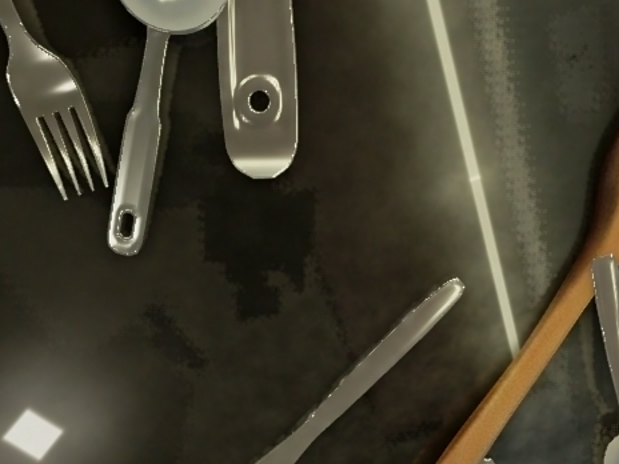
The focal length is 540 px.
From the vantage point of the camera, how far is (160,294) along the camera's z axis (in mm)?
246

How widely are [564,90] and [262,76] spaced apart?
0.134 m

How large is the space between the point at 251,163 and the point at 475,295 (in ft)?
0.408

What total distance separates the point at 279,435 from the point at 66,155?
0.522 feet

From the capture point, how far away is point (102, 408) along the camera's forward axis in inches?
9.99

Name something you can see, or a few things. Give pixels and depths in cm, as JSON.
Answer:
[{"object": "silver table knife", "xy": [276, 463], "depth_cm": 26.6}, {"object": "silver ladle", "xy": [252, 144], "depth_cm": 23.5}, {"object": "silver fork", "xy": [55, 91], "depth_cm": 22.4}]

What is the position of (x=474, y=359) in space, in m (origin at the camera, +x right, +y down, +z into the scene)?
(0.086, 0.066, 0.268)

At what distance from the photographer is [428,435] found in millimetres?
275

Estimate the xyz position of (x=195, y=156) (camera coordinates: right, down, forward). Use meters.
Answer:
(-0.046, -0.029, 0.236)

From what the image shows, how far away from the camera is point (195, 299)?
248 millimetres

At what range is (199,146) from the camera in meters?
0.236

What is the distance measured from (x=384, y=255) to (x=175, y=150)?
10.2cm

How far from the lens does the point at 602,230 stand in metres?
0.253

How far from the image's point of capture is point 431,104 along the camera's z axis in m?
0.241

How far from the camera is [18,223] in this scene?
235mm
